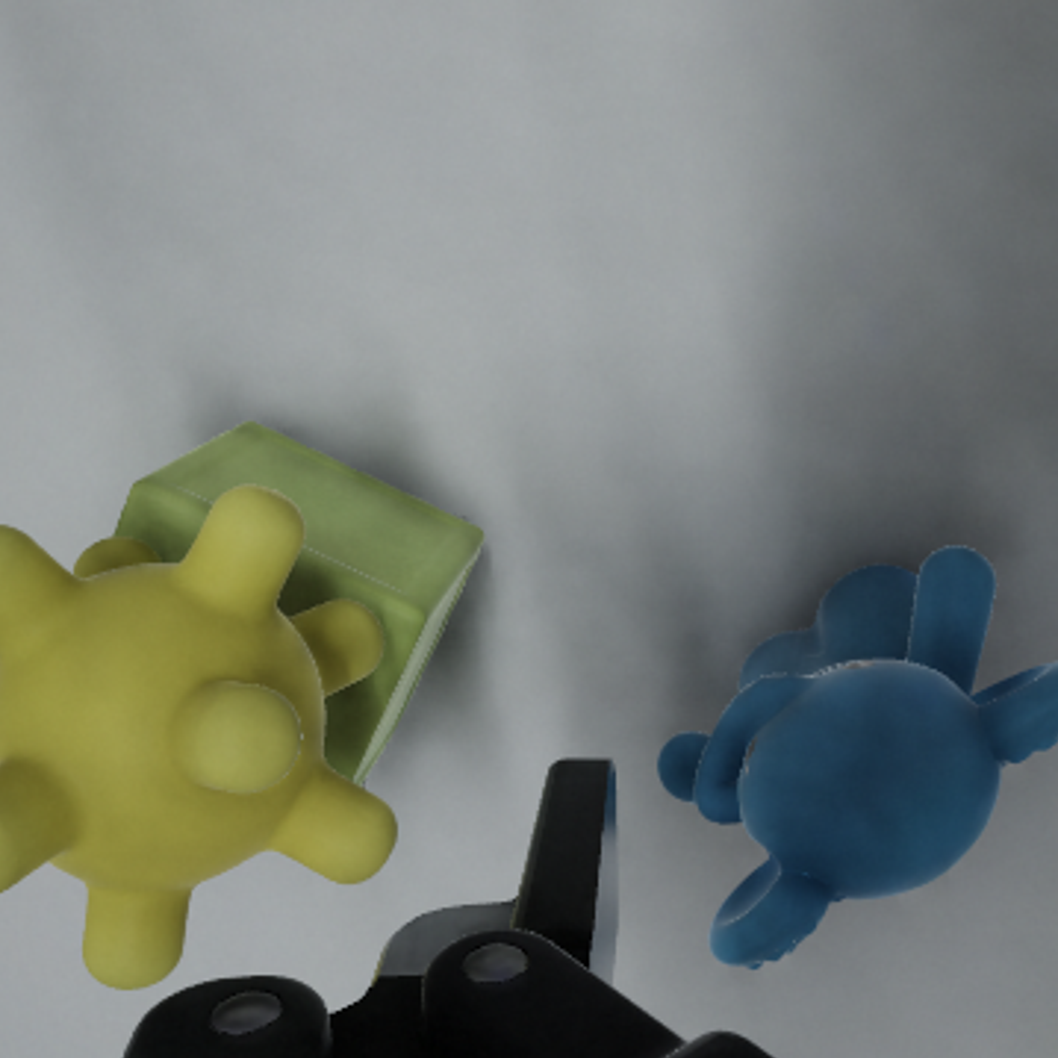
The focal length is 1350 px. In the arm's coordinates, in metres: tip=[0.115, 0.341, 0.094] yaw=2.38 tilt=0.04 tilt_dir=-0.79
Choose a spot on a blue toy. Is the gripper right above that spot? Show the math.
Blue toy: at (909, 791)
Where the gripper would land: (874, 515)
Gap right in the image ≈ -0.003 m
Gap up in the image ≈ -0.019 m
Image right, in the arm's axes = (cos(yaw), sin(yaw)) = (cos(2.38), sin(2.38)) = (-0.724, 0.690)
Image up, in the arm's axes = (-sin(yaw), cos(yaw)) = (-0.690, -0.724)
Move = gap right × image right + gap up × image up = -0.003 × (-0.724, 0.690) + (-0.019) × (-0.690, -0.724) = (0.015, 0.012) m
New position = tip + move = (0.115, 0.341) + (0.015, 0.012) = (0.130, 0.353) m
Distance to move = √(0.015² + 0.012²) = 0.019 m
Lined up (within 0.02 m)? 0.019 < 0.02, so yes
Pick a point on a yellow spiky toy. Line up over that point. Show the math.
Yellow spiky toy: at (134, 732)
Where the gripper would land: (874, 515)
Gap right in the image ≈ -0.109 m
Gap up in the image ≈ 0.000 m
Image right, in the arm's axes = (cos(yaw), sin(yaw)) = (cos(2.38), sin(2.38)) = (-0.724, 0.690)
Image up, in the arm's axes = (-sin(yaw), cos(yaw)) = (-0.690, -0.724)
Move = gap right × image right + gap up × image up = -0.109 × (-0.724, 0.690) + 0.000 × (-0.690, -0.724) = (0.079, -0.075) m
New position = tip + move = (0.115, 0.341) + (0.079, -0.075) = (0.194, 0.266) m
Distance to move = √(0.079² + (-0.075)²) = 0.109 m
Lined up already (within 0.02 m)? 0.109 ≥ 0.02, so no
